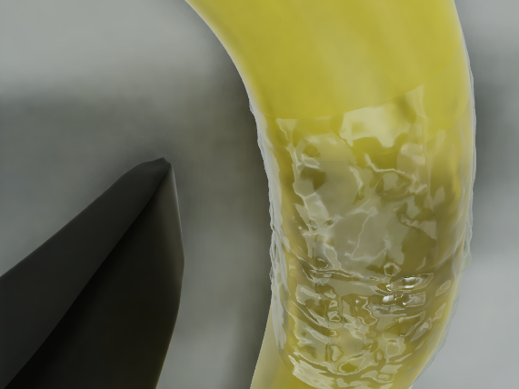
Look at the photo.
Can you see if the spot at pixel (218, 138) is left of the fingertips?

Yes

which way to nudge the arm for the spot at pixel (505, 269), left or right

Should be right.

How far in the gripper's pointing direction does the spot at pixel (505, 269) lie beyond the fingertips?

That'd be 0.029 meters.

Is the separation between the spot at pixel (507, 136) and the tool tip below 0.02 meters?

No

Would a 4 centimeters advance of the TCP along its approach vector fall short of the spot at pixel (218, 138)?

No

